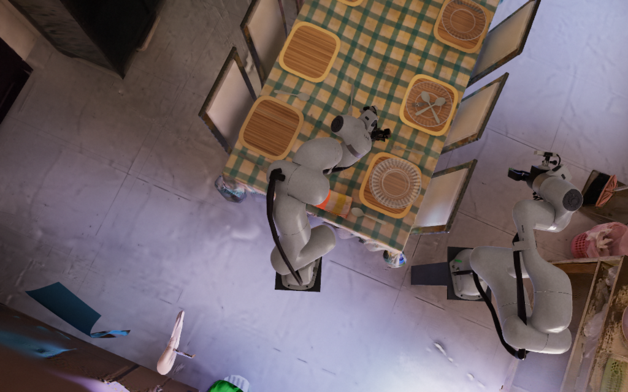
Query: Please tell me whether point (438, 195) or point (311, 186) is farther from the camera.
Result: Point (438, 195).
Query: Figure out whether point (492, 55) or point (315, 248) is nearer the camera.
Result: Point (315, 248).
Query: Is point (276, 40) set back farther from the camera than point (585, 212)?
Result: No.
Query: Give me the range from the camera to point (319, 276).
Result: About 2.08m.
Query: What distance is there between point (276, 40) and point (315, 248)?
Result: About 1.20m.
Query: Give an estimate of the distance between point (311, 186) and point (319, 276).
Result: About 0.72m.
